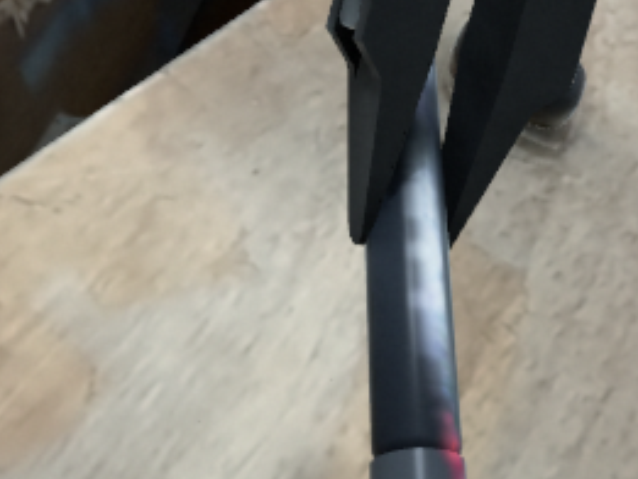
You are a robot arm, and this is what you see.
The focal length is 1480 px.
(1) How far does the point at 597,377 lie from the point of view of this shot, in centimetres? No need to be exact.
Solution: The depth of the point at 597,377 is 49 cm.
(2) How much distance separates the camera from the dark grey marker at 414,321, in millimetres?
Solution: The dark grey marker at 414,321 appears at a camera distance of 239 mm.
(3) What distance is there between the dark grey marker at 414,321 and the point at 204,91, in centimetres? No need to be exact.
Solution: The straight-line distance between the dark grey marker at 414,321 and the point at 204,91 is 28 cm.
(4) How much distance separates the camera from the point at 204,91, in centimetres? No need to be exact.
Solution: The depth of the point at 204,91 is 51 cm.
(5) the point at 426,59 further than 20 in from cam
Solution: no
